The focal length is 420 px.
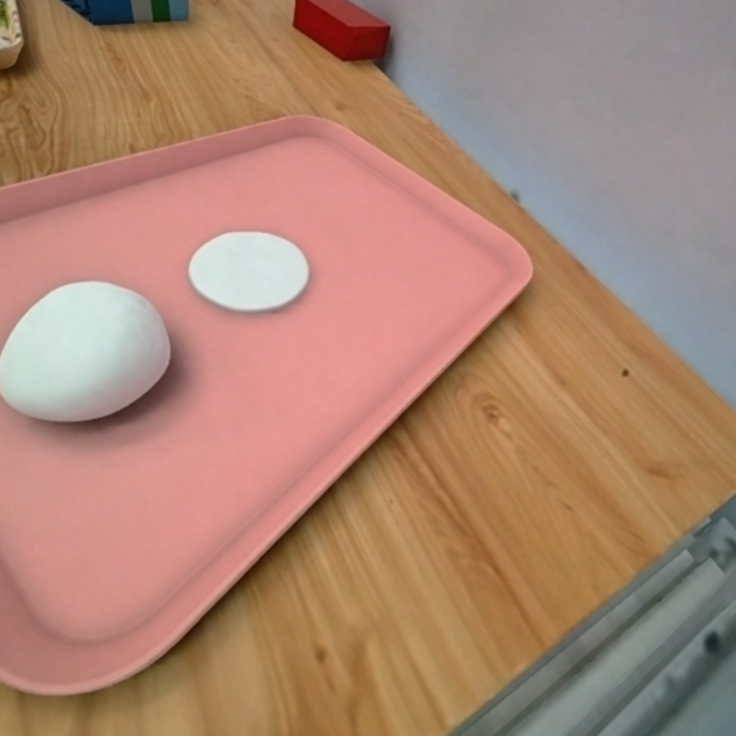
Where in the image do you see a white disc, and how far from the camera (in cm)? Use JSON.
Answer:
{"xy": [243, 260], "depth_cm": 22.3}

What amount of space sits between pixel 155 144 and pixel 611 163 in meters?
0.324

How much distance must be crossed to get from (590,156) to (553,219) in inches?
2.15

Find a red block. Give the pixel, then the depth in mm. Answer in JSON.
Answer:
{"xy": [350, 20], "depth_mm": 418}

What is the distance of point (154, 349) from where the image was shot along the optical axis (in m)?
0.159

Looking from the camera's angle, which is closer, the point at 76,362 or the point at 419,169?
the point at 76,362

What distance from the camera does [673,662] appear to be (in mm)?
221

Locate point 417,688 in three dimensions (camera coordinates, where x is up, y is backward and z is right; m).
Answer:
(-0.102, -0.147, 0.016)

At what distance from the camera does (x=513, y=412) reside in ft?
0.718

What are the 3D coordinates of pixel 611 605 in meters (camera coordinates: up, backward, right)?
(-0.102, -0.198, 0.106)

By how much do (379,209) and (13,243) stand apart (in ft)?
0.684

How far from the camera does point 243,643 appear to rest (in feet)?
0.466

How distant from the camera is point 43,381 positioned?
14.2 centimetres

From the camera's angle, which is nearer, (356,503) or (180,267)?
(356,503)

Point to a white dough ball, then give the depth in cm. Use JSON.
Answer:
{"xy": [76, 369], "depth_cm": 14.3}

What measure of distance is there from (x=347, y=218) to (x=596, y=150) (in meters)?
0.195

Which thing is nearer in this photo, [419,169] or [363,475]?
[363,475]

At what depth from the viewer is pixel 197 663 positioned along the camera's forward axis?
0.449ft

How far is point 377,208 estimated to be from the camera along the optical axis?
0.936 ft

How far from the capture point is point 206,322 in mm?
200
